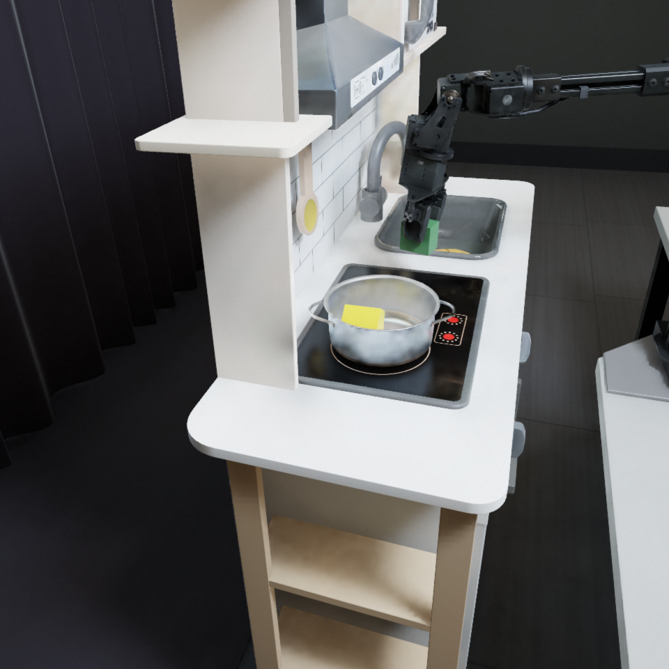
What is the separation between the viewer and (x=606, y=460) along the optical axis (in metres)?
0.727

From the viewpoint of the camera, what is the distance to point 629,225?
2.362m

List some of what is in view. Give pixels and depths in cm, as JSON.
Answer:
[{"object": "silver metal pot", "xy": [402, 300], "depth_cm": 72.3}, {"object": "wooden spoon", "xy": [304, 201], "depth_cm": 71.6}, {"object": "microwave door", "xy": [413, 3], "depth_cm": 82.2}, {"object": "tap spout", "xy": [376, 160], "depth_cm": 95.7}]

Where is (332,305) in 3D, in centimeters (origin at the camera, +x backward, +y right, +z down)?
(-69.6, -0.2, -3.3)

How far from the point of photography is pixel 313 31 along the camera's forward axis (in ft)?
1.827

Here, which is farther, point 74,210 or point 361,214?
point 74,210

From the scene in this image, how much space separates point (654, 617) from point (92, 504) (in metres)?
1.015

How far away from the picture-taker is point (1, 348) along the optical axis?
128.8cm

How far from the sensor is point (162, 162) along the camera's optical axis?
69.25 inches

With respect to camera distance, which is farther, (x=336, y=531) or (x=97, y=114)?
(x=97, y=114)

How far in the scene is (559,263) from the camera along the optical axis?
6.910 feet

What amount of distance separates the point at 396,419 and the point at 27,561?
0.875 m

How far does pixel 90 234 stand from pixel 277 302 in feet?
3.686

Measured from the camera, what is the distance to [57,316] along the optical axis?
57.52 inches

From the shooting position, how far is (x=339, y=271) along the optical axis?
0.855 m

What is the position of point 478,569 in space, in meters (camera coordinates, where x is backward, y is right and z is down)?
(-0.685, 0.152, 0.249)

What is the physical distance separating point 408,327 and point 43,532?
919 mm

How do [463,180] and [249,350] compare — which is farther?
[463,180]
